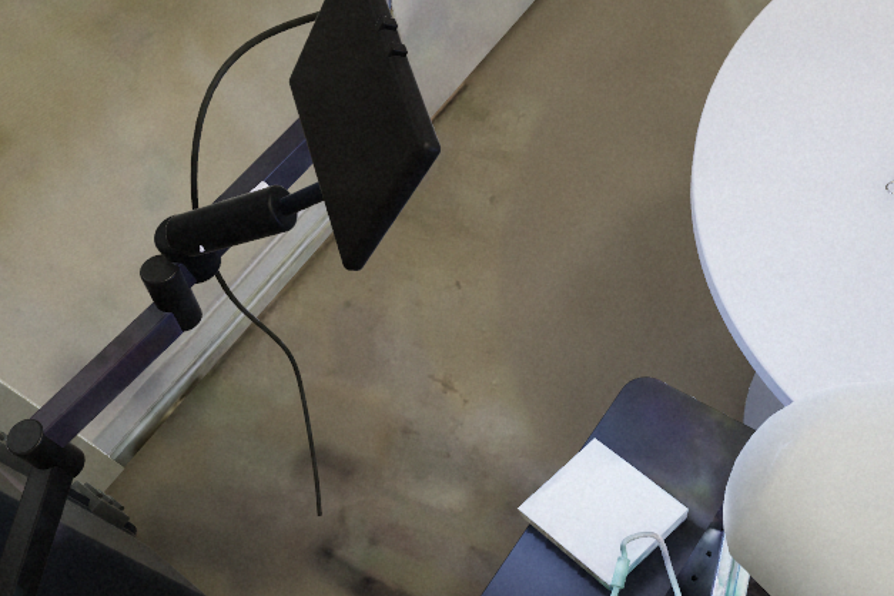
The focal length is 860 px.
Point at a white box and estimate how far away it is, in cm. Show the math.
Pixel: (579, 509)
Edges: (567, 554), (637, 470)
Apparent size = √((637 − 567)² + (554 − 470)²) = 109 px
Physical size ≈ 9.6 cm
Depth = focal length × physical size ÷ apparent size = 860 × 9.6 ÷ 109 = 75.7 cm
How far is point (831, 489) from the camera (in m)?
0.332
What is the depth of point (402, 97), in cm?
40.7
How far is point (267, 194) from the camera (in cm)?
53.8
